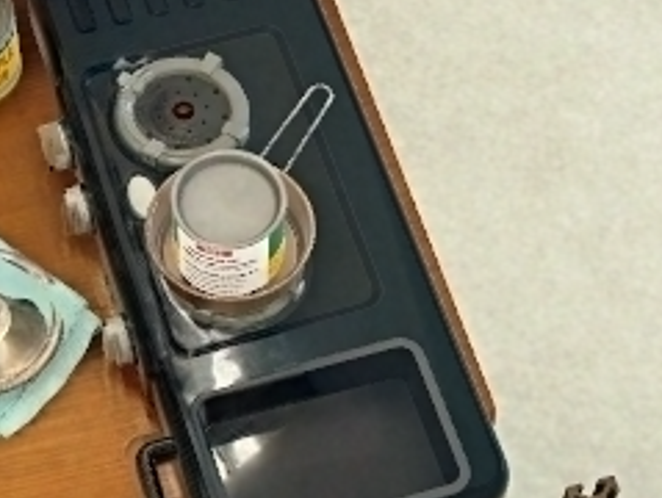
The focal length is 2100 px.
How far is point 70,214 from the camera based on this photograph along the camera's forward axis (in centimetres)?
127.7

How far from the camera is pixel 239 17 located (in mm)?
1334

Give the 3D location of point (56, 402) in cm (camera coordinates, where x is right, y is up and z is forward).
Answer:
(-16.1, -9.0, 123.7)

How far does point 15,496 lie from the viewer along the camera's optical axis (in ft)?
3.952

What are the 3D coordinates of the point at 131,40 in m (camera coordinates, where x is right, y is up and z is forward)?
(-0.124, 0.130, 1.321)

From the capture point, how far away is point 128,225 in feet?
4.107

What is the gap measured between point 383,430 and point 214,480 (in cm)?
11.5

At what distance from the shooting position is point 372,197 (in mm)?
1268

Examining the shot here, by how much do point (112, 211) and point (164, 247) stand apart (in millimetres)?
46

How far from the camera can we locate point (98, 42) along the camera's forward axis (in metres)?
1.319

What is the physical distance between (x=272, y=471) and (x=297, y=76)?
259 millimetres

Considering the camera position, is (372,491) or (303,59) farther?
(303,59)

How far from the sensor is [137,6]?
4.378ft

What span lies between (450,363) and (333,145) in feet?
0.540

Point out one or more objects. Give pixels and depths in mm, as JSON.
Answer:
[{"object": "saucepan", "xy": [294, 219], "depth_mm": 1242}]

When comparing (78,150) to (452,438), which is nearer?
(452,438)

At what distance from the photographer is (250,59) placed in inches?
51.98
